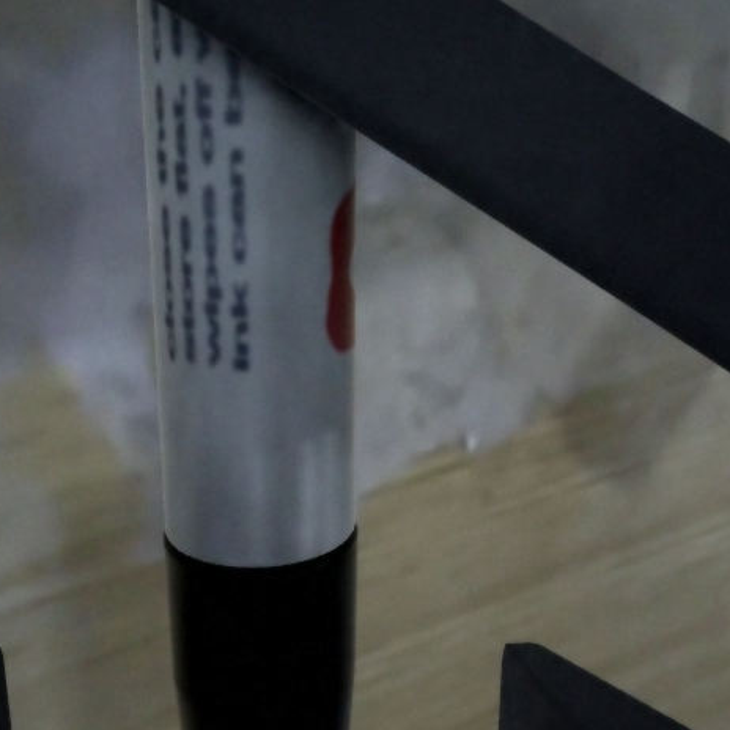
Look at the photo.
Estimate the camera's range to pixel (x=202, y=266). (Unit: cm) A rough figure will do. 6 centimeters
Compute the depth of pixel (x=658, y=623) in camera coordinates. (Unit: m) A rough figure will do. 0.22 meters
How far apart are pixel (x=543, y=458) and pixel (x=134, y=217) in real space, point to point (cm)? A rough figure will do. 10 centimeters
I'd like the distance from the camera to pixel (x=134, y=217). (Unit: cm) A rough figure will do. 15 centimeters
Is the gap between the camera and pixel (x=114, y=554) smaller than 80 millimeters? no
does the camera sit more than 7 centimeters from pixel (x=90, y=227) yes
